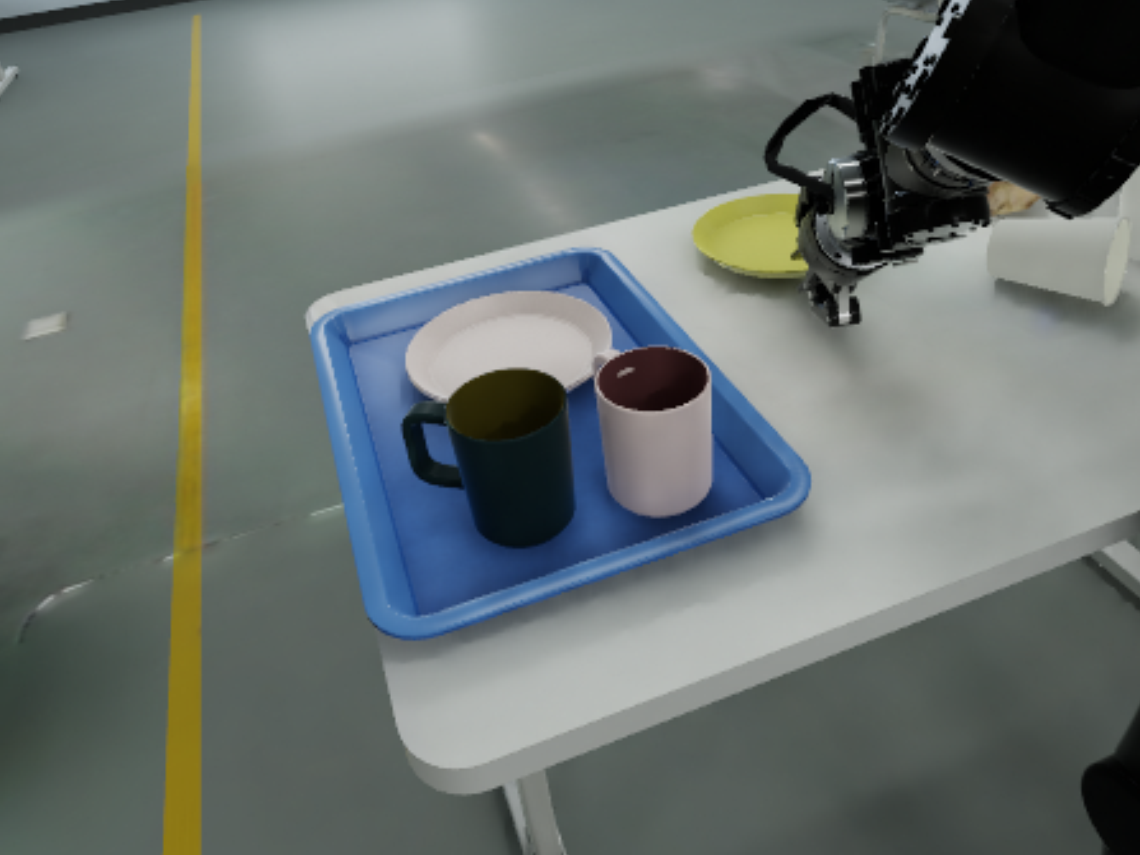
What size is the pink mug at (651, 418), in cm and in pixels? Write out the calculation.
Physical size ≈ 12.0 cm
Edge pixels: (651, 347), (651, 517)
Size in pixels = 517 - 347 = 170 px
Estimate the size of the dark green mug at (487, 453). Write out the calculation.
Physical size ≈ 11.6 cm
Edge pixels: (481, 375), (494, 543)
Size in pixels = √((494 - 481)² + (543 - 375)²) = 169 px
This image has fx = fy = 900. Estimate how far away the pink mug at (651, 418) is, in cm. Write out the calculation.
Distance = focal length · physical size / size in pixels = 900 · 12.0 / 170 = 63.5 cm
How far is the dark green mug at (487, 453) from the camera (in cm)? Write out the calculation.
Distance = focal length · physical size / size in pixels = 900 · 11.6 / 169 = 61.8 cm
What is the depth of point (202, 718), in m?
1.426
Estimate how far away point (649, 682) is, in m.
0.529
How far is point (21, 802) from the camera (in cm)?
133.5
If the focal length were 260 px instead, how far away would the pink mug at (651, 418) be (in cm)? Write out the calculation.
Distance = focal length · physical size / size in pixels = 260 · 12.0 / 170 = 18.4 cm
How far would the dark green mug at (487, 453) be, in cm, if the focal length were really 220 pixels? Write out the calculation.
Distance = focal length · physical size / size in pixels = 220 · 11.6 / 169 = 15.1 cm
